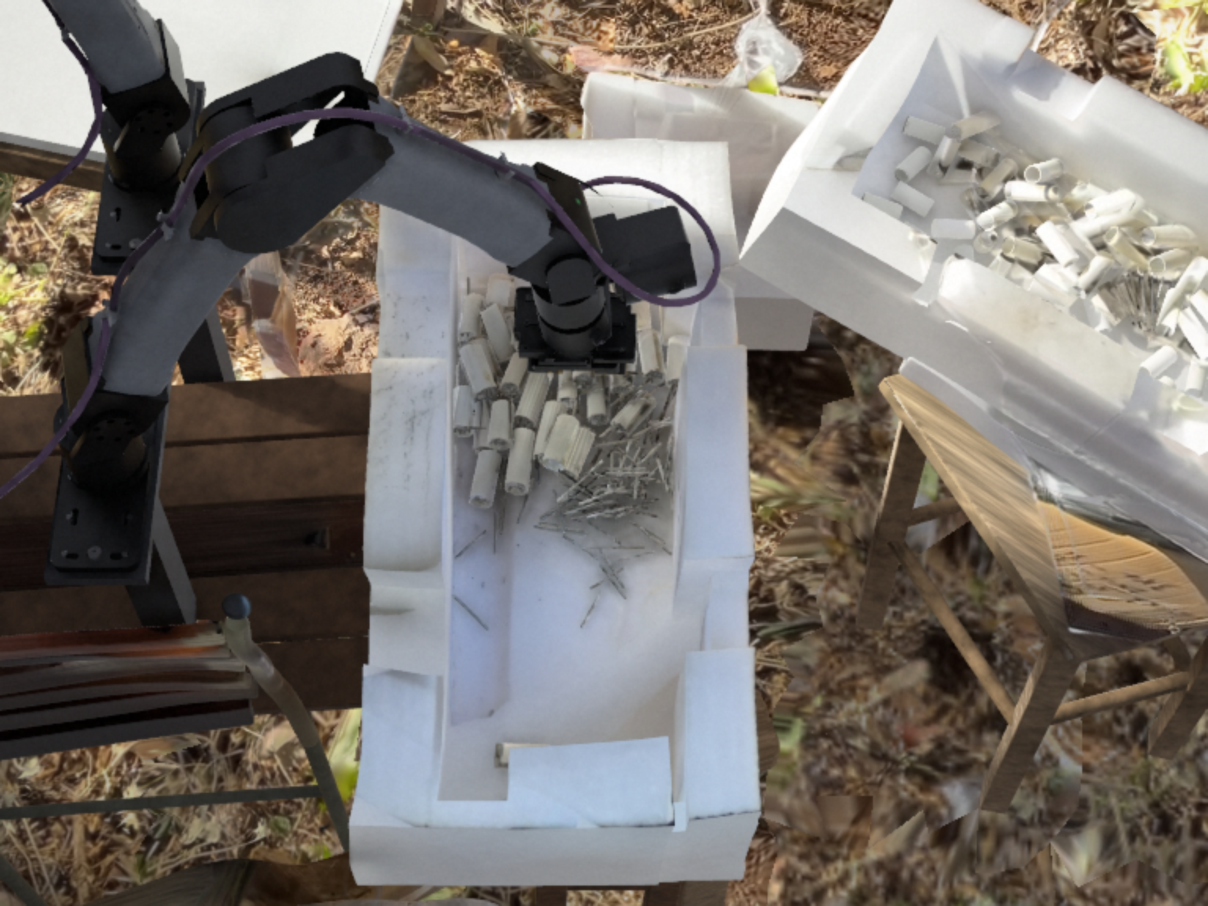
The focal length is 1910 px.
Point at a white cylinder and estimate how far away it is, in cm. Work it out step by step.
Location: (565, 442)
Opposite edges: (551, 470), (570, 415)
Size in the image = √((570 − 551)² + (470 − 415)²) = 58 px
Real size ≈ 5.0 cm
Distance from the camera = focal length × real size ÷ size in the image = 1910 × 5.0 ÷ 58 = 164.7 cm
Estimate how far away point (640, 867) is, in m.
1.474
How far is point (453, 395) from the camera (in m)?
1.694
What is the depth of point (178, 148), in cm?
169.3
